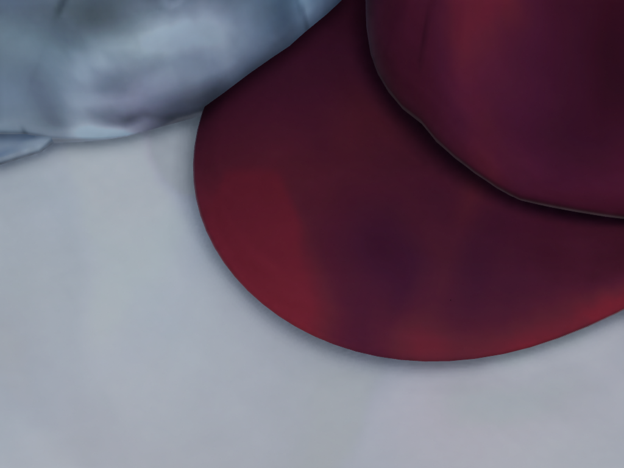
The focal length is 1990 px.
In this picture, how far from the camera is the surface at (205, 222)? In cm, please. Answer: 60.2 centimeters
Estimate depth: the surface at (64, 219). In cm, please. Answer: 61.9 centimeters
Estimate the distance between the camera and the surface at (570, 134). In cm, please. Answer: 56.5 centimeters
Range to the surface at (308, 216)? In cm, please. Answer: 59.1 centimeters
Work out how far the surface at (189, 301) is from the camera's viewpoint. In cm, please. Answer: 60.2 centimeters
Find the distance between the surface at (154, 425) and the camera. In cm, please. Answer: 58.5 centimeters
